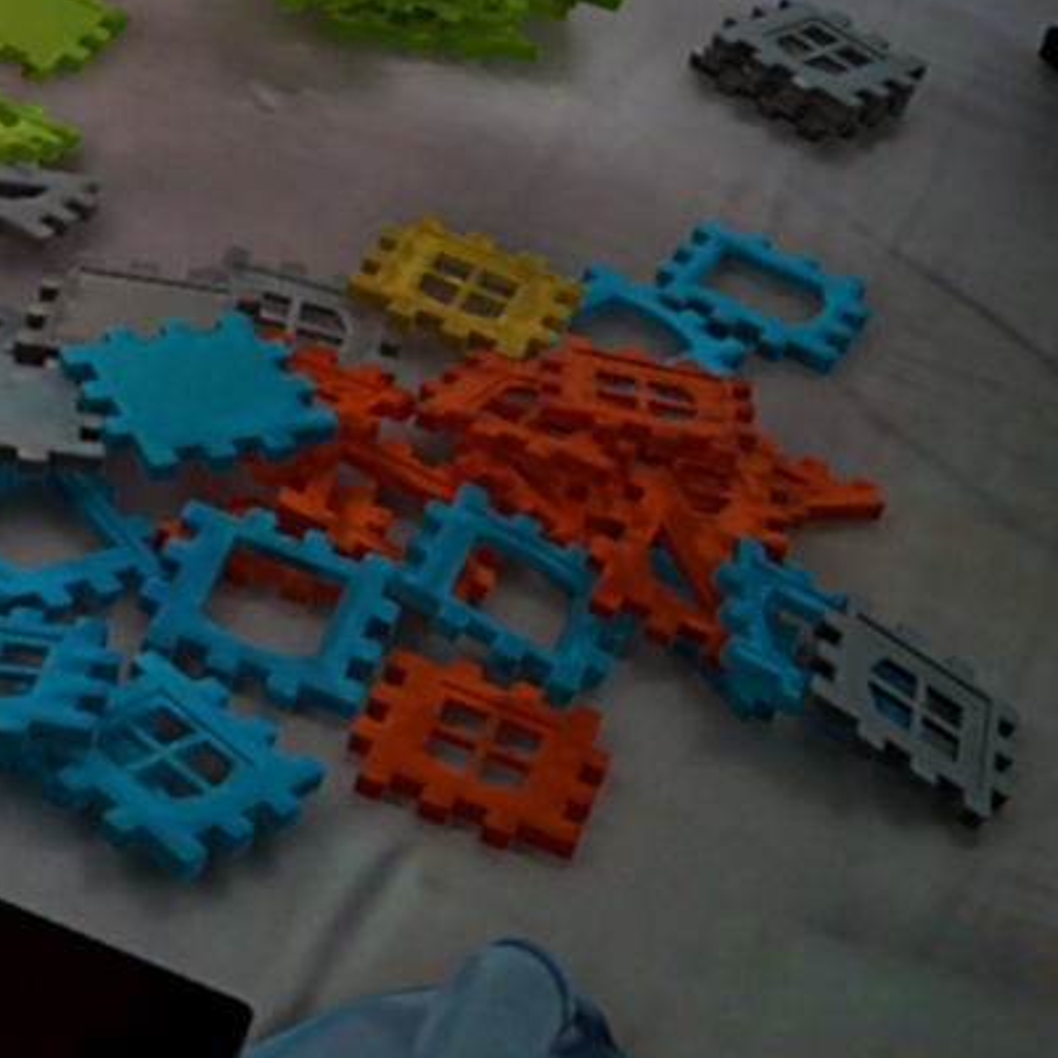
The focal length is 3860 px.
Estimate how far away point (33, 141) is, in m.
1.006
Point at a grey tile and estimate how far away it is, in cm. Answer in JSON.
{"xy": [776, 27], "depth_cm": 115.6}
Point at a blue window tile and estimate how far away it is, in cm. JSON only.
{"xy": [146, 694], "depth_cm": 81.8}
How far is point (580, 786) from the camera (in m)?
0.836
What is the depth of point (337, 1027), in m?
0.746
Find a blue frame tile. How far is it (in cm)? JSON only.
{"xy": [511, 538], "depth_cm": 90.3}
